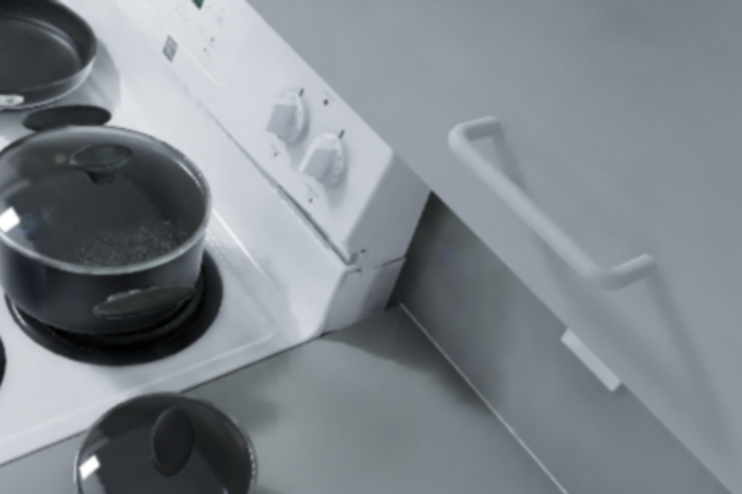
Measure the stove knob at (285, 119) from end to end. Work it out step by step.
True size ≈ 4.8 cm
Opposite edges: (277, 136), (298, 95)
Size in the image = √((298 − 277)² + (136 − 95)²) = 46 px
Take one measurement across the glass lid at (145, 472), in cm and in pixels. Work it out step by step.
True size ≈ 15.2 cm
Opposite edges: (73, 472), (256, 472)
Size in the image = 256 − 73 = 183 px
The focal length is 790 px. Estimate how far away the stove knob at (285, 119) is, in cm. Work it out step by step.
Depth = focal length × true size ÷ size in the image = 790 × 4.8 ÷ 46 = 82.4 cm
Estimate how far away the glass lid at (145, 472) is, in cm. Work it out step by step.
Depth = focal length × true size ÷ size in the image = 790 × 15.2 ÷ 183 = 65.6 cm
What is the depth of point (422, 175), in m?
0.41
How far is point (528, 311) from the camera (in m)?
0.83
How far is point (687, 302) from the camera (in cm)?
31.4
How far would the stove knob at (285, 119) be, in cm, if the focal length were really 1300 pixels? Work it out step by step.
Depth = focal length × true size ÷ size in the image = 1300 × 4.8 ÷ 46 = 135.7 cm
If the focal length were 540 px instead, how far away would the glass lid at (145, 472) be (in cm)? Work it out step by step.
Depth = focal length × true size ÷ size in the image = 540 × 15.2 ÷ 183 = 44.9 cm
